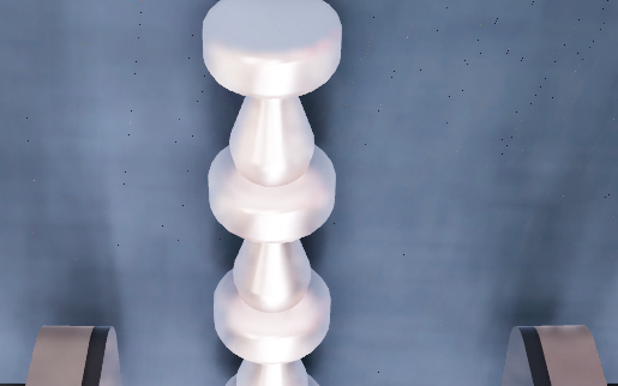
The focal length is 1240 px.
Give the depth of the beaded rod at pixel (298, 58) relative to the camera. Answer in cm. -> That's 9.7 cm.
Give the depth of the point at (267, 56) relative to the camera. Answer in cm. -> That's 9.7 cm.
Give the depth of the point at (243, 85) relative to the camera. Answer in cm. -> That's 9.8 cm.
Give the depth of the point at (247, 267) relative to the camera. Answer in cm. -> That's 11.6 cm.
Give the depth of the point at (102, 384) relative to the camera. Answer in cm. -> That's 11.3 cm.
